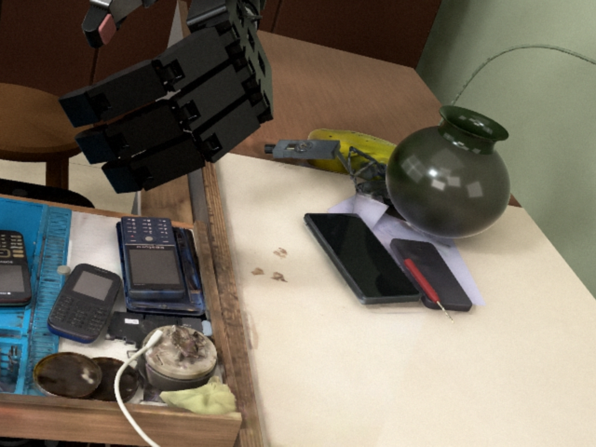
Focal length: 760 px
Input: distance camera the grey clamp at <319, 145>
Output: 101.5 centimeters.
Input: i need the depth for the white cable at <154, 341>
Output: 62.9 centimeters.
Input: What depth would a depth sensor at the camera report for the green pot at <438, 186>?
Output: 92.7 centimeters.
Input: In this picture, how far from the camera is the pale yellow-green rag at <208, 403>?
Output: 60.1 centimeters.
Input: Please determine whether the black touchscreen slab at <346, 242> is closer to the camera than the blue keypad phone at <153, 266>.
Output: No.
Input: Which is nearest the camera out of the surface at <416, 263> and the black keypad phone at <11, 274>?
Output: The black keypad phone at <11, 274>.
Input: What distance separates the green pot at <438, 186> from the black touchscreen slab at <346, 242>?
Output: 13.6 centimeters.
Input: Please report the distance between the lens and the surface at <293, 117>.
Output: 121.7 centimeters.
